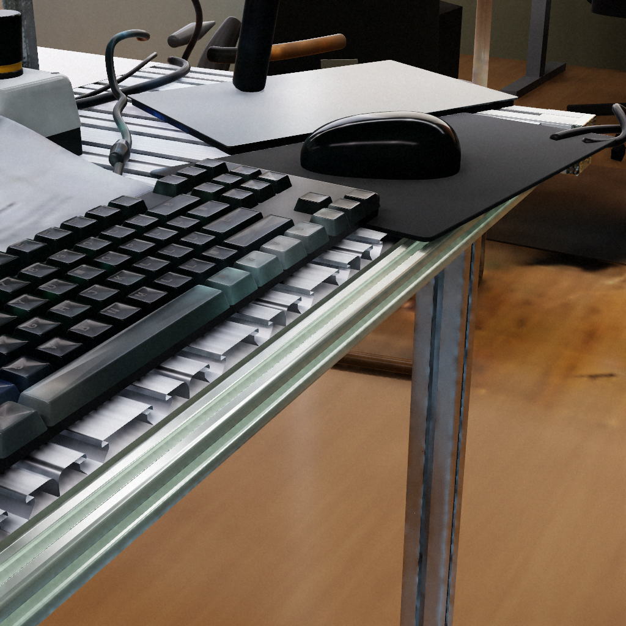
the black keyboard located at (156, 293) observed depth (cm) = 44.6
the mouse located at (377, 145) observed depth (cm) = 65.7
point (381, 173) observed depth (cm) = 66.2
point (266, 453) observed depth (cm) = 173.6
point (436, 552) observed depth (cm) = 93.5
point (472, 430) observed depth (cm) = 180.5
